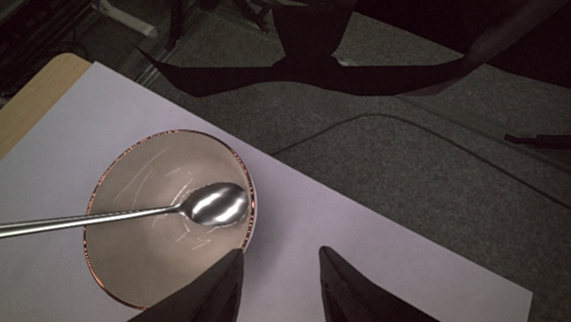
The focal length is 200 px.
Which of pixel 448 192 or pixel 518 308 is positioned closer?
pixel 518 308

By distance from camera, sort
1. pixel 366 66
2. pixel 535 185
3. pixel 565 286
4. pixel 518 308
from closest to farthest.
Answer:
1. pixel 366 66
2. pixel 518 308
3. pixel 565 286
4. pixel 535 185

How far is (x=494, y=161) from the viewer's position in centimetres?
85.1

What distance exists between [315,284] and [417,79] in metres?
0.192

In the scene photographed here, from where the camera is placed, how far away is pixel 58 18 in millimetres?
1159

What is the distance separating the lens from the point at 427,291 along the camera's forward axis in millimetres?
168

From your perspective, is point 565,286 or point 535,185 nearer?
point 565,286

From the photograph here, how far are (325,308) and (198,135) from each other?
12.9 cm

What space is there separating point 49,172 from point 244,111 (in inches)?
31.21

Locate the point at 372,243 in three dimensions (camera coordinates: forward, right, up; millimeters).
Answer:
(179, 76, -72)

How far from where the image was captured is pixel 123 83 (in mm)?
236

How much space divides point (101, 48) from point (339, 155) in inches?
57.17

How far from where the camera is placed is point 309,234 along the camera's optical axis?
0.601 feet

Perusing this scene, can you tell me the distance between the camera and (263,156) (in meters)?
0.205

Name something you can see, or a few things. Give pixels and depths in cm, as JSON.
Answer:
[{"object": "silver metal spoon", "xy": [206, 206], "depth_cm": 16.6}]

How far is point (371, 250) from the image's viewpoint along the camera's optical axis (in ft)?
0.583

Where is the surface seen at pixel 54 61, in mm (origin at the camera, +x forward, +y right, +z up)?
(277, -336, 143)

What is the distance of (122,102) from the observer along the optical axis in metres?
0.229
